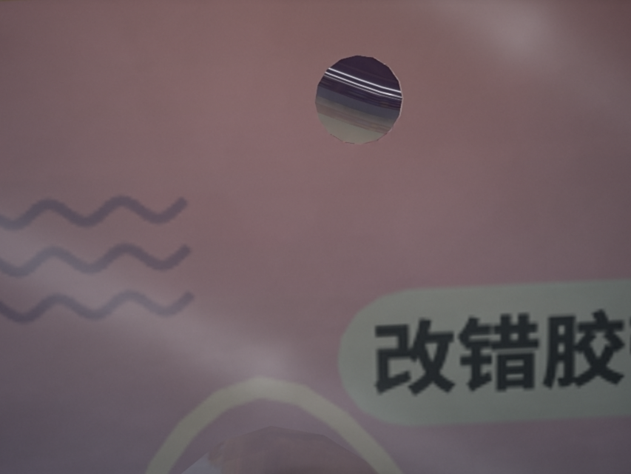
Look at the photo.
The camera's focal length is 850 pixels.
What is the depth value of the spot at pixel x=515, y=44? Give it in millimeters. Just the number. Answer: 69
How far would I have to move to get from the spot at pixel x=515, y=44 to the spot at pixel x=424, y=224 in a straight line? Give it in millimeters. Just the number. Answer: 16
How far does the spot at pixel x=90, y=330 lie from the point of view of this shot? Give it in millimeters. Just the number. Answer: 72
How far away from the viewer does the spot at pixel x=424, y=224 sit? Give it in millimeters. Just the number. Answer: 71
depth of the spot at pixel x=135, y=118
Give it in millimeters. Just the number. Answer: 69
What's the camera depth reading for the spot at pixel x=333, y=152? Give it in millimeters. Just the number. Answer: 70
What's the camera depth reading for the spot at pixel x=211, y=437? Give it in millimeters. Just the number. Answer: 74
